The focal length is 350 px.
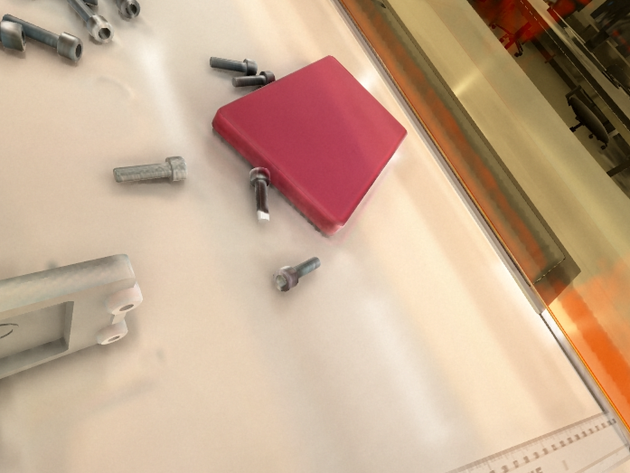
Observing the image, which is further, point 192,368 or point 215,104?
point 215,104

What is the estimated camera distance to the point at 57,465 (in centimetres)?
8.7

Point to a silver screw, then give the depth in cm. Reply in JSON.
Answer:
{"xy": [13, 36], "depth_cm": 13.0}

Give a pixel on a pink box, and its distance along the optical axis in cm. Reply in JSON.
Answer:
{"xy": [347, 152], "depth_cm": 20.8}

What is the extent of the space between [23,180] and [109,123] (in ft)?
0.137

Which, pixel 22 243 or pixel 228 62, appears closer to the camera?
pixel 22 243

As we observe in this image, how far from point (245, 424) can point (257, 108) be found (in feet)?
0.473

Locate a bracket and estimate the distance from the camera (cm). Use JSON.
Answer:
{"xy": [99, 306], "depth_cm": 8.0}

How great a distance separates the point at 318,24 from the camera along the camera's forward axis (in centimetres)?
30.6

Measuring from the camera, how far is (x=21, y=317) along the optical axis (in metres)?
0.074

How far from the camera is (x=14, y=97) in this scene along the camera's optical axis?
127 mm

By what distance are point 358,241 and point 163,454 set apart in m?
0.130

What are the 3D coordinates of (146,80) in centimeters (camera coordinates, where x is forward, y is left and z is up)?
(16.7, 8.0, 7.4)

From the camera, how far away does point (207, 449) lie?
0.106 meters

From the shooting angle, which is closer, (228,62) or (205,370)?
(205,370)

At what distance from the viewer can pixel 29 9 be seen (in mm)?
150

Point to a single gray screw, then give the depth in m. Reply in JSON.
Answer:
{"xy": [163, 169], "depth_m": 0.139}

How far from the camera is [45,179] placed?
0.119 meters

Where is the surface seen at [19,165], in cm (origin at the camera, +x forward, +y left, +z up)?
(11.7, 9.9, 2.4)

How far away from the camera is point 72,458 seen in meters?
0.089

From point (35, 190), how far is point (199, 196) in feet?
0.182
